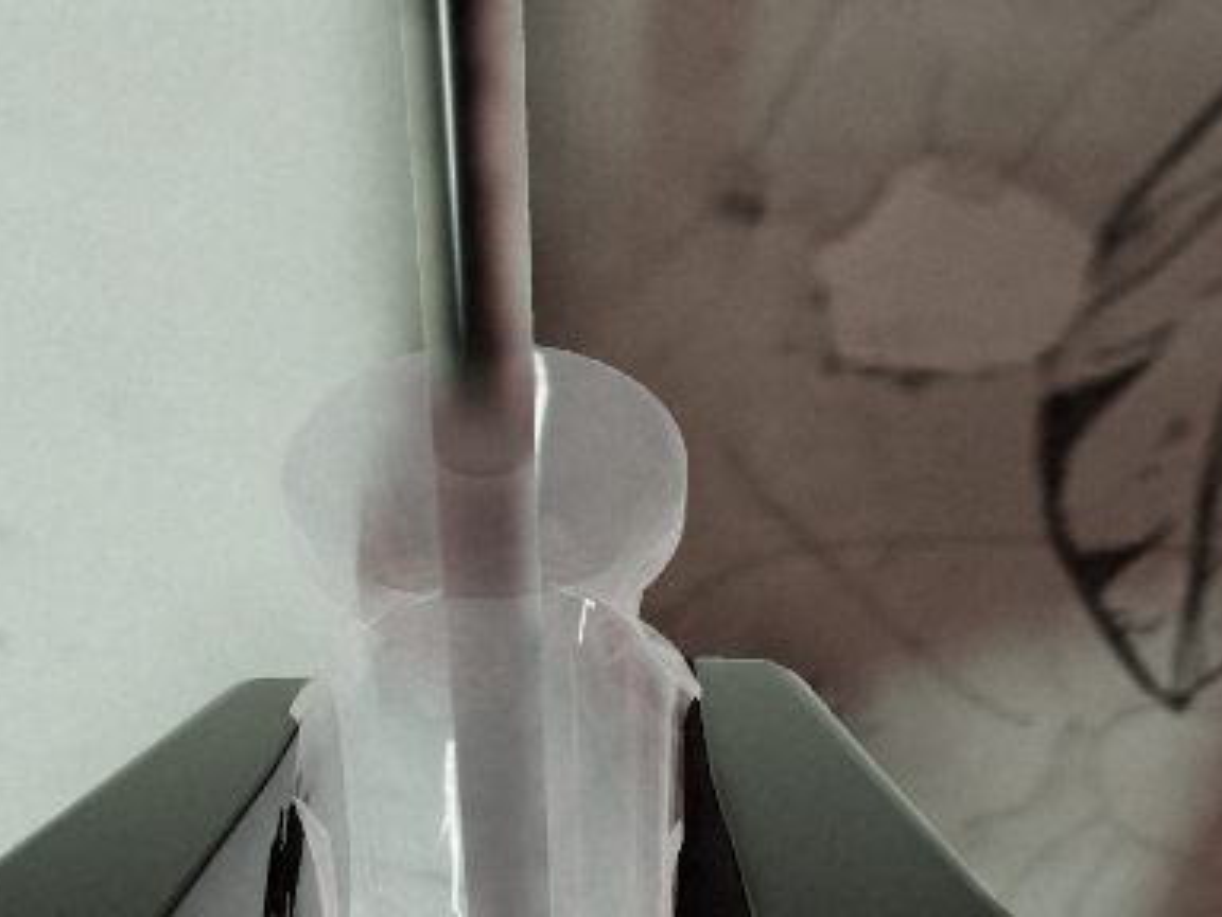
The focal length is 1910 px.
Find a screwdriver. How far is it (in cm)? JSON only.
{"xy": [469, 800], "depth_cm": 7.5}
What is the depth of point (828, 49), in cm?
8.0
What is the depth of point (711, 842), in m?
0.066
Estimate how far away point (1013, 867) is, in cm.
11.2
